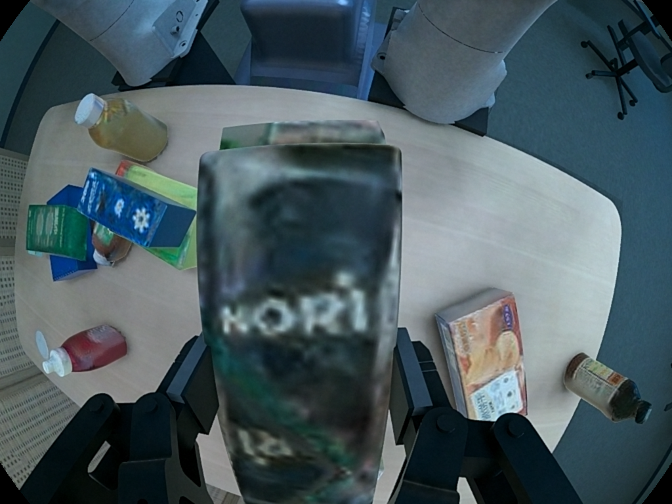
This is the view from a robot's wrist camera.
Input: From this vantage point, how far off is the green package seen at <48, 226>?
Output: ~263 millimeters.
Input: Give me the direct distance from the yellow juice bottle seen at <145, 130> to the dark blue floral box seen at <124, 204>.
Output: ~157 millimeters.
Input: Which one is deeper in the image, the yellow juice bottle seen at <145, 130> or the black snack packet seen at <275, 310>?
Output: The yellow juice bottle.
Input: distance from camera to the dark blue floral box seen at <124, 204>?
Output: ~201 millimeters.
